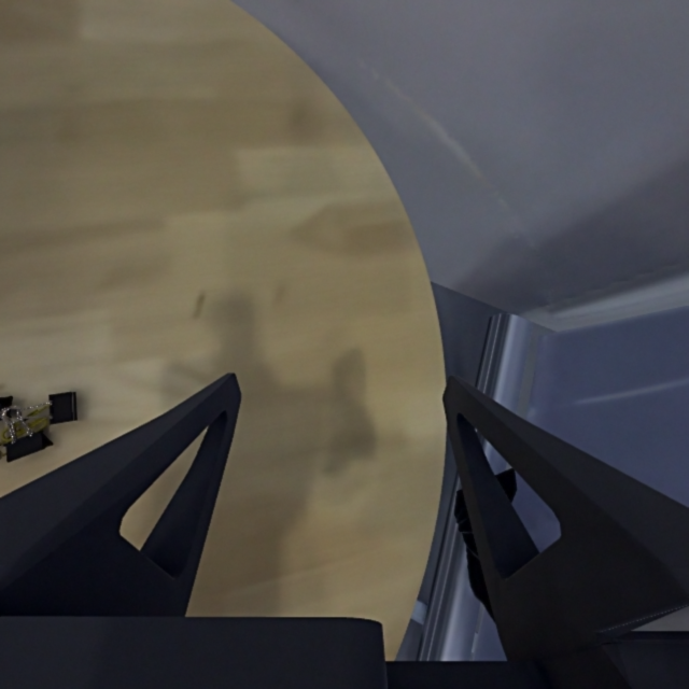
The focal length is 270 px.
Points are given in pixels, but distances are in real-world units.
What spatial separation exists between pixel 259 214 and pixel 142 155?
0.324 feet

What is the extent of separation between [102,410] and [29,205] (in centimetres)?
15.8

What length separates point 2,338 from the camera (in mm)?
184

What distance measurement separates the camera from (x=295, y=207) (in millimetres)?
220

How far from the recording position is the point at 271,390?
199mm

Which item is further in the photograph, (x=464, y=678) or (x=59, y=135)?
(x=59, y=135)

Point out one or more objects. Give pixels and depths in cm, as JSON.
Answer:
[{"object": "black binder clip", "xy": [61, 413], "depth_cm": 17.5}]

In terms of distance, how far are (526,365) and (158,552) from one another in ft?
2.629

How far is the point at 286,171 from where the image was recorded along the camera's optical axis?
0.733 ft

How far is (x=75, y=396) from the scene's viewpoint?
0.600 feet

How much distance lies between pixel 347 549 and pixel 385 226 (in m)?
0.245

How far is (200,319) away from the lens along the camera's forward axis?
20.0 centimetres

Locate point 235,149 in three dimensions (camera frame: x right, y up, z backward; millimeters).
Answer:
(-88, 157, -221)

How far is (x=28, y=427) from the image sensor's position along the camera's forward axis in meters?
0.172

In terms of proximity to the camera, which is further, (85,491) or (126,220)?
(126,220)

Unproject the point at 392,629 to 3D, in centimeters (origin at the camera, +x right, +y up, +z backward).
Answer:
(3.3, -19.5, -18.8)

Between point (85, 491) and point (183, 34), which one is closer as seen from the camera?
point (85, 491)

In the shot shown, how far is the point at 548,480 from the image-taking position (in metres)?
0.060
